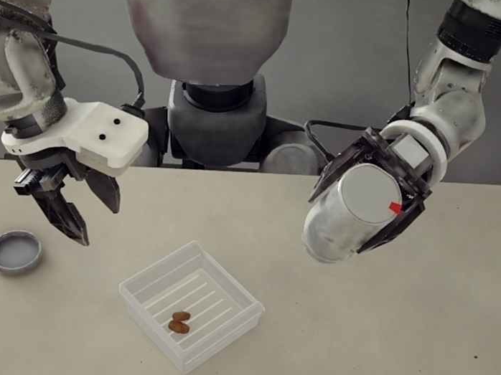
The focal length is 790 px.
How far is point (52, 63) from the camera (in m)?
1.507
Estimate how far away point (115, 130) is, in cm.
60.5
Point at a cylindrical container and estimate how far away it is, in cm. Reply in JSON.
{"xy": [323, 241], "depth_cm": 65.8}
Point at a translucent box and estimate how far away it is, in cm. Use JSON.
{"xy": [186, 290], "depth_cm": 78.1}
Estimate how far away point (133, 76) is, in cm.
227.8
